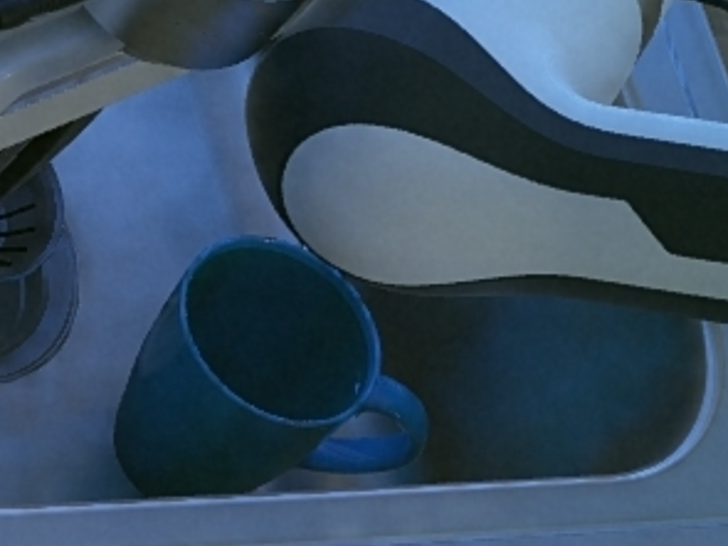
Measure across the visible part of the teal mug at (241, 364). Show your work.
True size ≈ 9.4 cm
Endpoints: (126, 383), (379, 343)
Size in the image = √((379 − 126)² + (383 − 343)²) = 256 px
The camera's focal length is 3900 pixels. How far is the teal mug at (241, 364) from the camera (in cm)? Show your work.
Distance from the camera = focal length × true size / size in the image = 3900 × 9.4 / 256 = 143.2 cm
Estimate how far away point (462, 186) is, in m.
1.17
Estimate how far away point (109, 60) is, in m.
1.35
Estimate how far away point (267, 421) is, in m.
1.39
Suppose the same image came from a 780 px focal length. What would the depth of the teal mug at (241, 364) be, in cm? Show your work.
Distance from the camera = focal length × true size / size in the image = 780 × 9.4 / 256 = 28.6 cm
